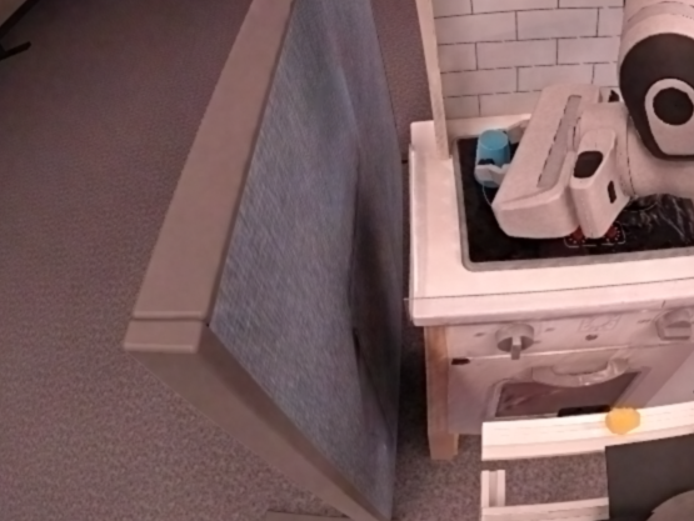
the surface at (231, 109) depth value - 0.32 m
closest to lens, the surface at (30, 194) or the surface at (355, 63) - The surface at (355, 63)
the surface at (231, 109) to the surface at (420, 258) dist - 0.26 m
point-to-point distance the surface at (206, 492)–the surface at (567, 270) - 0.92 m
the surface at (567, 270) z-depth - 0.47 m
spatial distance the surface at (355, 63) to the surface at (30, 194) - 1.74 m
distance camera to the surface at (206, 492) - 1.02 m
